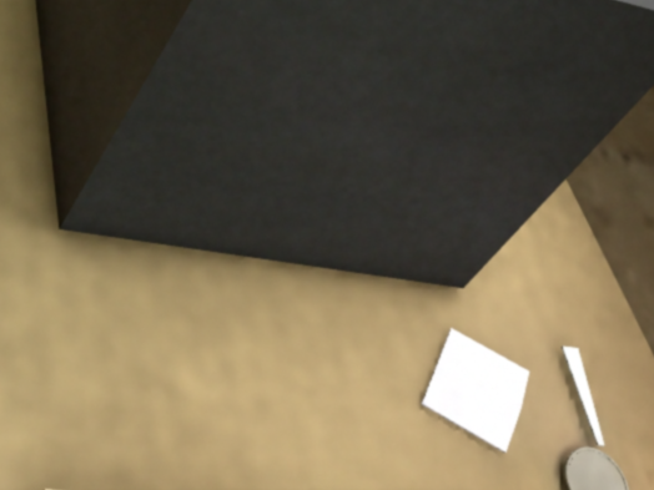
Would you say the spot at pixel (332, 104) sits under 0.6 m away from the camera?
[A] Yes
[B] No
[A] Yes
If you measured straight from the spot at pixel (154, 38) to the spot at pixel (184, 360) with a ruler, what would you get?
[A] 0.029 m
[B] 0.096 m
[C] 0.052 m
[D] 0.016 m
[B] 0.096 m
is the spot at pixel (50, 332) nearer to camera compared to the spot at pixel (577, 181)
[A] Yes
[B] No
[A] Yes
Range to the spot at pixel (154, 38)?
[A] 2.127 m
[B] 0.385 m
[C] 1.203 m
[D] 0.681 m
[B] 0.385 m
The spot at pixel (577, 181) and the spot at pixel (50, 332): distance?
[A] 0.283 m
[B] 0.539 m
[A] 0.283 m
